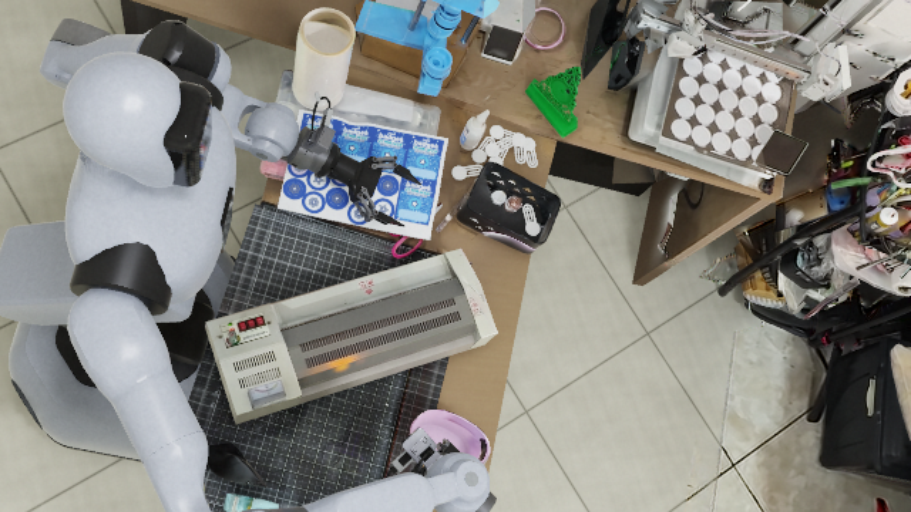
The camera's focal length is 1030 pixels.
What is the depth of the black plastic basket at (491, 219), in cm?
202.7
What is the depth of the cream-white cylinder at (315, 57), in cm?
186.6
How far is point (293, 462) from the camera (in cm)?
187.1
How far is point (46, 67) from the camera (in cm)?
174.3
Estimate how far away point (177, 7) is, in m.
2.062
